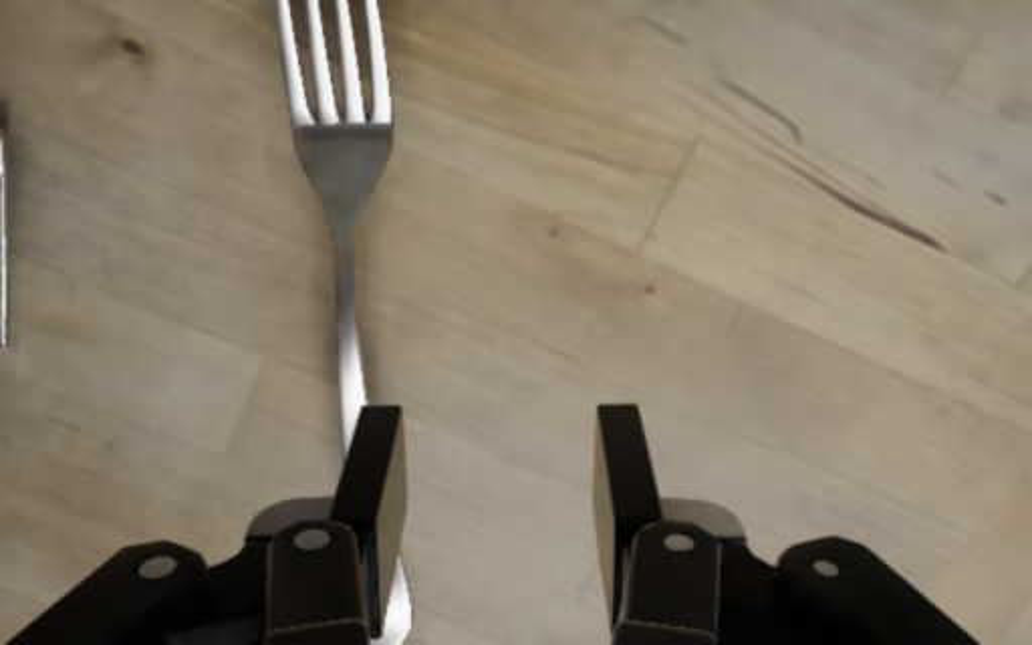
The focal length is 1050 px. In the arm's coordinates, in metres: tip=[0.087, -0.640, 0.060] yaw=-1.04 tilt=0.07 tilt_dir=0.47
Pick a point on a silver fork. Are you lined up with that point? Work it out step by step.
Silver fork: at (339, 178)
Spot straight below the gripper: (504, 286)
Gap right in the picture ≈ -0.040 m
Gap up in the picture ≈ 0.030 m
Picture right, in the arm's axes = (cos(yaw), sin(yaw)) = (cos(-1.04), sin(-1.04)) = (0.506, -0.862)
Picture up, in the arm's axes = (-sin(yaw), cos(yaw)) = (0.862, 0.506)
Move = gap right × picture right + gap up × picture up = -0.040 × (0.506, -0.862) + 0.030 × (0.862, 0.506) = (0.006, 0.050) m
Target = tip + move = (0.087, -0.640) + (0.006, 0.050) = (0.093, -0.590) m
Distance to move = √(0.006² + 0.050²) = 0.050 m
Lined up (within 0.02 m)? 0.050 ≥ 0.02, so no
